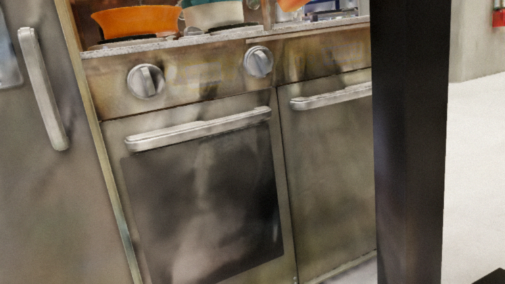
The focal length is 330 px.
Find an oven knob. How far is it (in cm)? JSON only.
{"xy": [146, 87], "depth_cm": 48.3}
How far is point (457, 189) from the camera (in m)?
1.093
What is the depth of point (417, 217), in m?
0.449
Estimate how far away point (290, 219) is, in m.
0.682
